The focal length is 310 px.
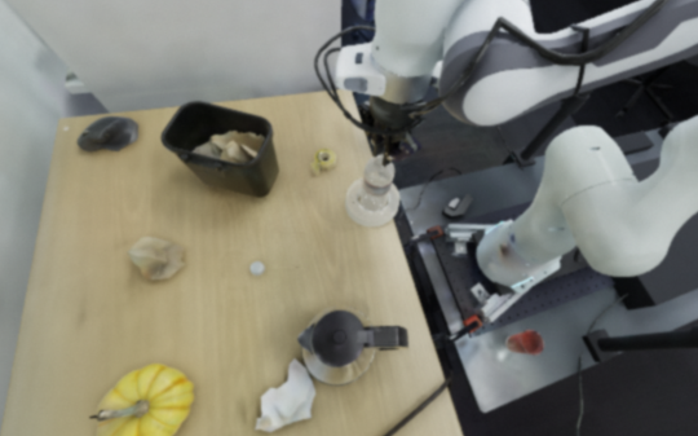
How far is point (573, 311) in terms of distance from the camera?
747mm

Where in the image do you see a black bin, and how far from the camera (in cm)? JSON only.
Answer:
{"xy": [241, 177], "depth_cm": 66.8}

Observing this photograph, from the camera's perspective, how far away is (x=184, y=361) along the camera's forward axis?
62.3cm

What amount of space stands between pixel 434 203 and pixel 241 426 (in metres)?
0.677

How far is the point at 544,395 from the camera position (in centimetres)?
129.8

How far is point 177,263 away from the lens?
2.272 feet

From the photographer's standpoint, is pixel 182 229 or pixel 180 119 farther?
pixel 182 229

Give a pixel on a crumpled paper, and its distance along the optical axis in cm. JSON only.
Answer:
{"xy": [167, 261], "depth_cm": 68.5}

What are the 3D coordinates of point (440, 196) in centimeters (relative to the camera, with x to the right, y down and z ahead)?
(28.5, -6.9, 88.9)

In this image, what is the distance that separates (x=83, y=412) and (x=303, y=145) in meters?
0.666

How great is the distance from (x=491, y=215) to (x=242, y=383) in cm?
73.2

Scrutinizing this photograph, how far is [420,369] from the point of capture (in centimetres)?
61.0

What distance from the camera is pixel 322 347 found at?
1.492 feet

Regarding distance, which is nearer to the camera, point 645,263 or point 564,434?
point 645,263

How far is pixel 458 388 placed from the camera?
1316 mm

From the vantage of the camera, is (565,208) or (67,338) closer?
(565,208)

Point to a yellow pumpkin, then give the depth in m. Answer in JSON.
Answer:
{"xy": [154, 422], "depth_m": 0.528}

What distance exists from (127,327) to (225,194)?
0.319m

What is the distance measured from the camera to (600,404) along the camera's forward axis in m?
1.278

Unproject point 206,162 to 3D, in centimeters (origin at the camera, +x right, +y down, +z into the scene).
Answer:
(-26.2, -10.9, 62.8)
